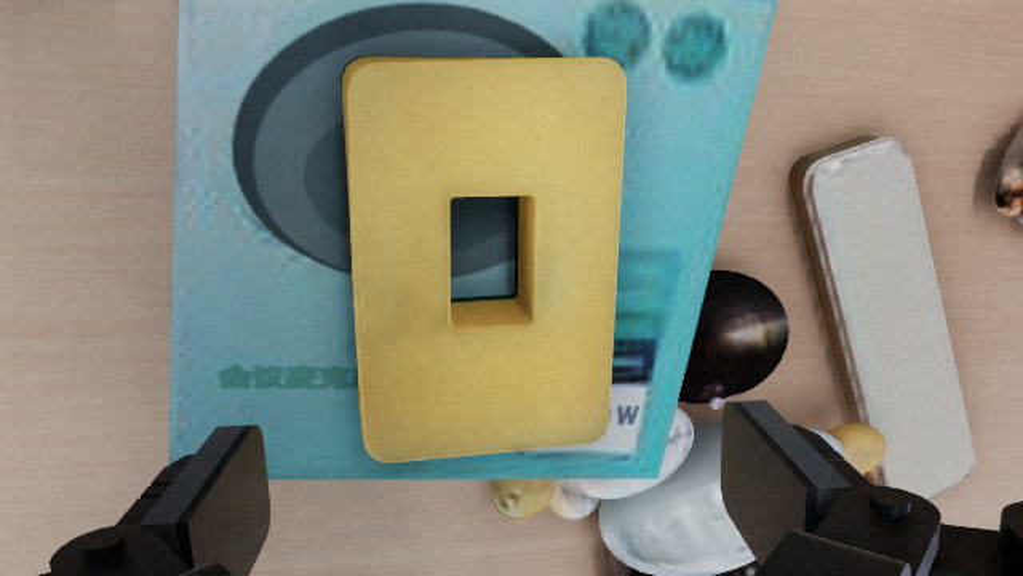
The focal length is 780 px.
Of the yellow sponge seen at (438, 146) and the flat case seen at (870, 336), the shallower in depth is the yellow sponge.
The true length of the yellow sponge seen at (438, 146), not its pixel size, is 4 in.
Between the yellow sponge seen at (438, 146) and the flat case seen at (870, 336), the distance is 10 in.
